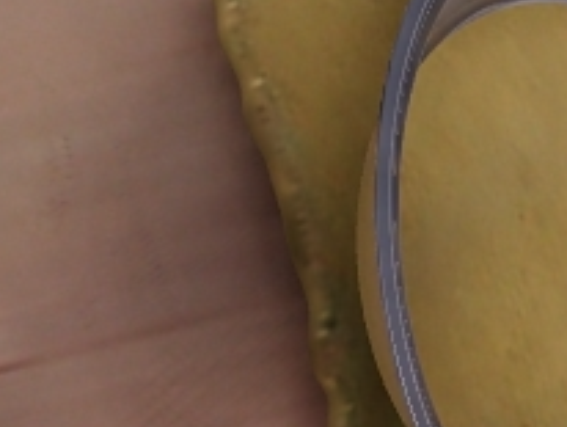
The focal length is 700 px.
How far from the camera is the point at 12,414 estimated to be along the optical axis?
91mm

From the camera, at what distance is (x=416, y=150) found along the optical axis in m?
0.099

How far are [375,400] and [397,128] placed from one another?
1.65 inches

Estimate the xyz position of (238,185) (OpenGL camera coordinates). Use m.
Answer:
(-0.007, 0.004, -0.102)

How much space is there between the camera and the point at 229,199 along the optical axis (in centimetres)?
10.1

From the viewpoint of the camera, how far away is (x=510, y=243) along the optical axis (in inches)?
3.97

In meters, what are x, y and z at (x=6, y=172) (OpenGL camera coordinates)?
(-0.040, 0.007, -0.096)

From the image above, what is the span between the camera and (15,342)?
3.65 inches

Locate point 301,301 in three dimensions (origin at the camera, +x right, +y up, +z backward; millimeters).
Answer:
(3, -13, -101)

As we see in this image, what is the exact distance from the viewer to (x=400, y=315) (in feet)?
0.219

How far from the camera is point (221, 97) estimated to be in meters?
0.103

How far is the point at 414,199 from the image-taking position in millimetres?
98

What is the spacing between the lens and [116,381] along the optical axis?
95 millimetres
